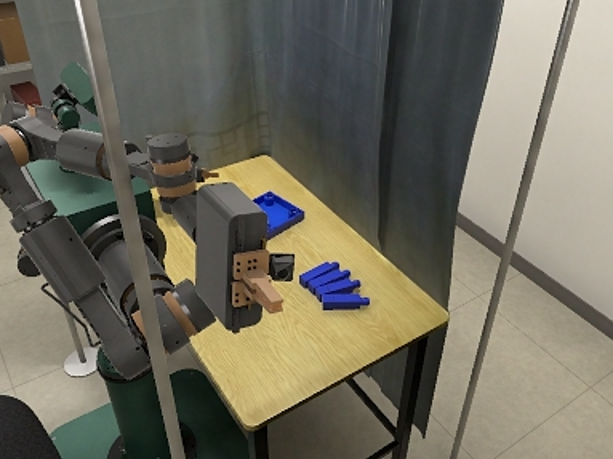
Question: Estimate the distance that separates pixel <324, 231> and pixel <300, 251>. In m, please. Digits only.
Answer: 0.12

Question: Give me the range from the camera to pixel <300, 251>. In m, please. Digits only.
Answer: 1.78

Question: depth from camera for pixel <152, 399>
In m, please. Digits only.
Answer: 1.59

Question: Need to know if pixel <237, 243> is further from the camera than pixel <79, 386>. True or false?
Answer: false

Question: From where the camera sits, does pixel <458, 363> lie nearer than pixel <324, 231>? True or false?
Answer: false

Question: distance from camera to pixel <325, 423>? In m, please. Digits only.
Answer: 2.18

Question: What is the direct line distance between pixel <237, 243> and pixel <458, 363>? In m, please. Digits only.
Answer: 1.95

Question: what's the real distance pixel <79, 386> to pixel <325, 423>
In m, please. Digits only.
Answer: 0.92

